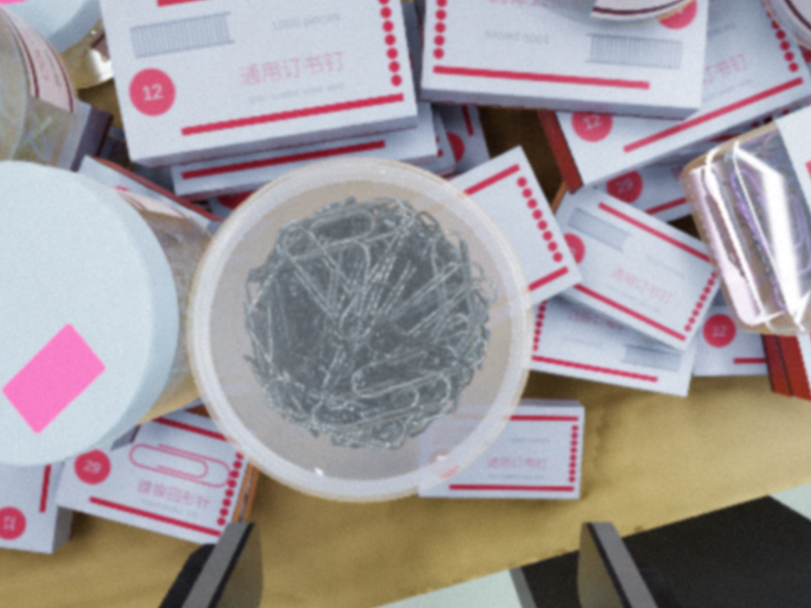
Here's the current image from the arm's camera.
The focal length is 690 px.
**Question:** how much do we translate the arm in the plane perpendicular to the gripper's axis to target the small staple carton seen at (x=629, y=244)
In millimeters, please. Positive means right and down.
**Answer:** (+58, -73)

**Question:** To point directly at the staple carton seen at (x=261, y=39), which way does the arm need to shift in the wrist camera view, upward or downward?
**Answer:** up

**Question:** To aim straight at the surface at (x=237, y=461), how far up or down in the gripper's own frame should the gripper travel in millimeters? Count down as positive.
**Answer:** -7

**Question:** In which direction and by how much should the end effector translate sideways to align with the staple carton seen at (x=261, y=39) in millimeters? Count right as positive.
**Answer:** -36

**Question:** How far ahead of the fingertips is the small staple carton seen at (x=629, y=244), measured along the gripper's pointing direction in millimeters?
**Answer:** 35

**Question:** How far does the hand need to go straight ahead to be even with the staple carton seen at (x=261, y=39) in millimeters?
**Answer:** 13

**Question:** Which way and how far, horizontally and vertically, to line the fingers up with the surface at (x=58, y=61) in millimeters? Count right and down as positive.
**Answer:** (-93, -120)

